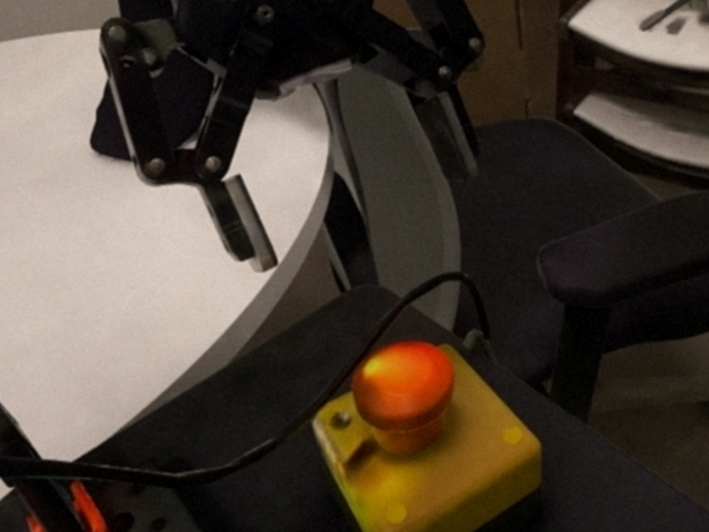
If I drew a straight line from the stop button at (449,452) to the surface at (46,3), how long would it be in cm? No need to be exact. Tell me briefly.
About 144 centimetres, straight-line.
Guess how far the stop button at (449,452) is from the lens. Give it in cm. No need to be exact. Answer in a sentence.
That's 31 centimetres.
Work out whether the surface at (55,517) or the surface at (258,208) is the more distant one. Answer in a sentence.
The more distant is the surface at (258,208).
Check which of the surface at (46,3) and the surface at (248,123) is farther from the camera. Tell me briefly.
Looks like the surface at (46,3).
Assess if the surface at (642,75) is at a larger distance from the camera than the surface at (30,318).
yes
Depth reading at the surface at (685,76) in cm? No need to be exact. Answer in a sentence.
Its depth is about 110 centimetres.
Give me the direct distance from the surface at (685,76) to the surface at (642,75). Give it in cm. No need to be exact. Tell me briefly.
Close to 7 centimetres.
